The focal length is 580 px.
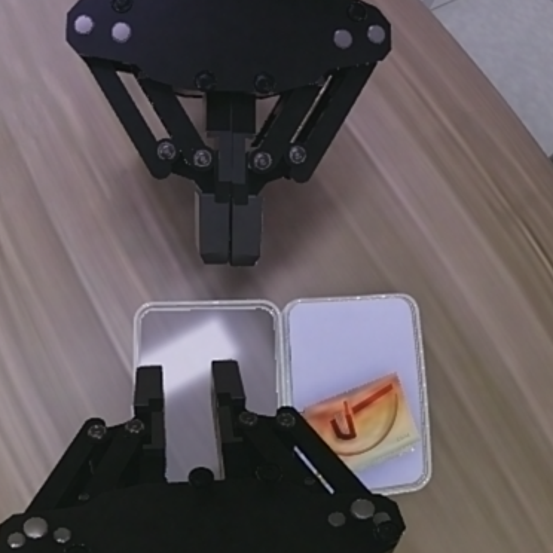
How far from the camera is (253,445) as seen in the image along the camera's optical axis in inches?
5.81

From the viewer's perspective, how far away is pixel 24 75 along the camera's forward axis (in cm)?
24.8

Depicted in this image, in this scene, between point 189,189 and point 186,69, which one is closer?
point 186,69

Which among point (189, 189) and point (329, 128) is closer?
point (329, 128)

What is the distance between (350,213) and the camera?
255 mm

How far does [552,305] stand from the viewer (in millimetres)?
259

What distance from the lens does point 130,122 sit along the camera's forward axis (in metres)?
0.147

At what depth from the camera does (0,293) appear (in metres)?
0.222

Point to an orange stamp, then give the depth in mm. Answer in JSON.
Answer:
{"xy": [369, 411], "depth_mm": 222}

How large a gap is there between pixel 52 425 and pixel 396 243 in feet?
0.535

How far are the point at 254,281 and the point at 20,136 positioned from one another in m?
0.125

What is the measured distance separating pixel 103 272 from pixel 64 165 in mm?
53

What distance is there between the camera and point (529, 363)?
9.84 inches

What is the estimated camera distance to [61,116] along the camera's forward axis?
0.246 metres

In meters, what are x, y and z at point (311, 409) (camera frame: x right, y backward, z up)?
(0.014, -0.218, -0.051)

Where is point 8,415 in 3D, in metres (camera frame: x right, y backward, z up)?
(-0.104, -0.210, -0.059)

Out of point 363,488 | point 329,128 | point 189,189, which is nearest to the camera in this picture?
point 363,488

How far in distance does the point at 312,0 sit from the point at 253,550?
0.449ft
